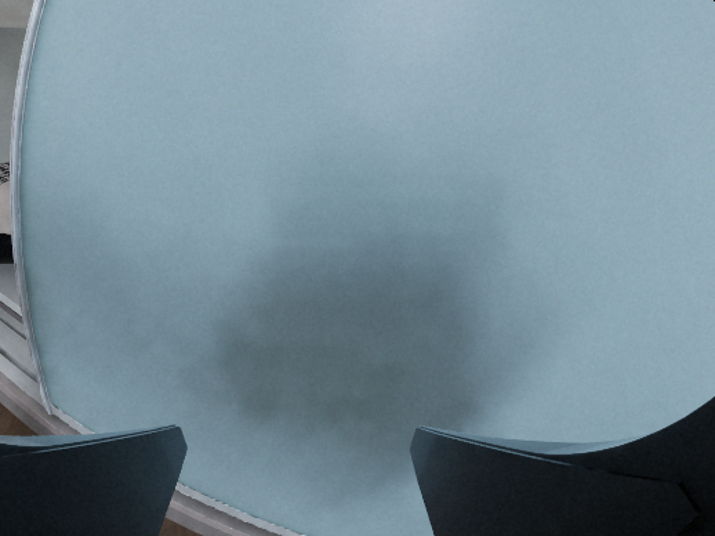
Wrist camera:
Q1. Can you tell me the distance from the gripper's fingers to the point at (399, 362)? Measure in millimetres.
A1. 79 mm

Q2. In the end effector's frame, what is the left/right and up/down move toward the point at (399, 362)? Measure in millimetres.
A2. right: 48 mm, down: 16 mm

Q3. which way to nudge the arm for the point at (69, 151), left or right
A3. left

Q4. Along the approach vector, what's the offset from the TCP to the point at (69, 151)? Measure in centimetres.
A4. 11 cm

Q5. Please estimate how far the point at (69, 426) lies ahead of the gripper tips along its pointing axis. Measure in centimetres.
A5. 13 cm

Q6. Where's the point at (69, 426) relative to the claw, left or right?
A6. left

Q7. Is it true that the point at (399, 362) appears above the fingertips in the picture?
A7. yes

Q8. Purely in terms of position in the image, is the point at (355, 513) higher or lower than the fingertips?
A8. lower

